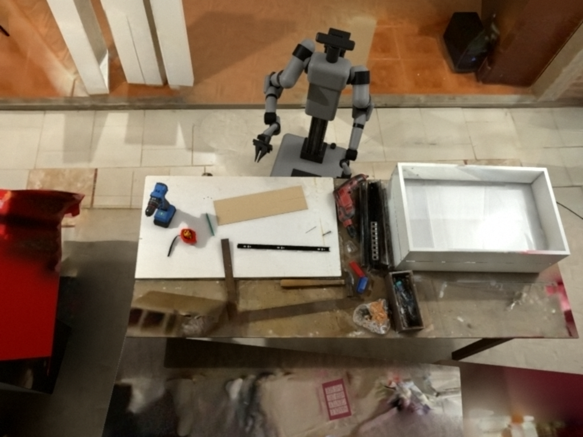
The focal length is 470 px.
**Question:** Measure the white open box at (478, 201) to the thin rectangular board at (241, 209), straight line.
**Answer:** Approximately 1.17 meters

**Question:** is the camera less than 1 meter away from the white drawer at (485, 267)
Reply YES or NO.
**Answer:** NO

**Question:** Estimate how far from the lens the large white panel at (152, 264) is.
**Answer:** Approximately 2.17 meters

**Question:** Given 5 meters, is pixel (234, 347) nearer the camera than that? Reply YES or NO.
**Answer:** YES

**Question:** Guess how far the thin rectangular board at (241, 209) is from the lens.
**Answer:** Approximately 2.32 meters

**Question:** depth from camera for the white open box at (478, 201)
**Answer:** Approximately 2.33 meters

